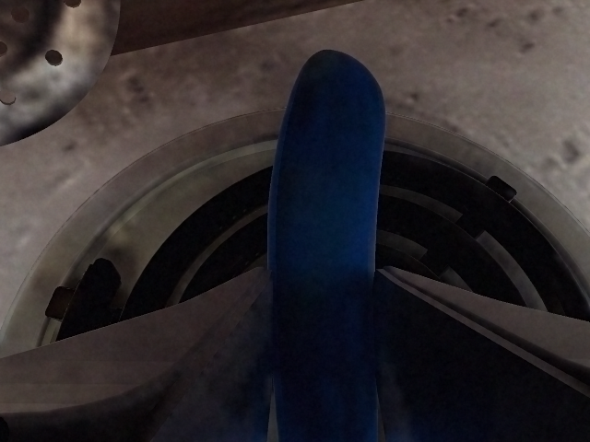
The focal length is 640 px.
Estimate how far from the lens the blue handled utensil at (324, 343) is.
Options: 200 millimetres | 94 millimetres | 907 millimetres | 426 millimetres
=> 94 millimetres
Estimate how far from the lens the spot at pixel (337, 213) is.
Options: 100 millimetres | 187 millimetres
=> 100 millimetres
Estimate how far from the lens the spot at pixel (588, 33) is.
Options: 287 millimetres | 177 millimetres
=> 177 millimetres
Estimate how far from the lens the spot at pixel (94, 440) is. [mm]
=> 22 millimetres.
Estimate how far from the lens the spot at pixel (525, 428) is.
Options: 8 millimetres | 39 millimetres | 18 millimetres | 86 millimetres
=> 39 millimetres
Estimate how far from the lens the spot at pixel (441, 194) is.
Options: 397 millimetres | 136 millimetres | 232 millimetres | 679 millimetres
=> 136 millimetres
